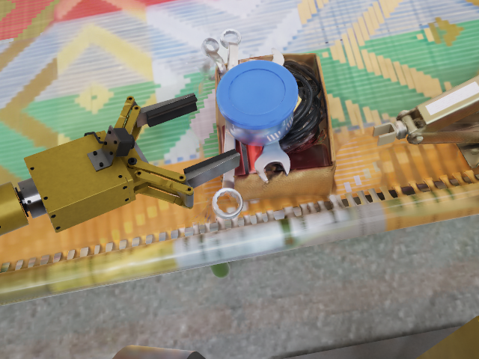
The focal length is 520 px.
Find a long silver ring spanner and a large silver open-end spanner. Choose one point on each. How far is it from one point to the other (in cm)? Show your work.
Long silver ring spanner: at (229, 184), depth ≈ 63.8 cm
Large silver open-end spanner: at (272, 152), depth ≈ 65.5 cm
Offset in the image plane ≈ 6.6 cm
Depth offset = 65.5 - 63.8 = 1.7 cm
Total distance = sqrt(offset in the image plane^2 + depth offset^2) = sqrt(6.6^2 + 1.7^2) = 6.8 cm
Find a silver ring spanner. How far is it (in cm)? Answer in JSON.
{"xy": [221, 72], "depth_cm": 72.5}
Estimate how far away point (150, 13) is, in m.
0.91
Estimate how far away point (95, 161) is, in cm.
57.1
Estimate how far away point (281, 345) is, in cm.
106.4
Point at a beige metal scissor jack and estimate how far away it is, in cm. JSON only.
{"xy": [427, 118], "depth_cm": 65.3}
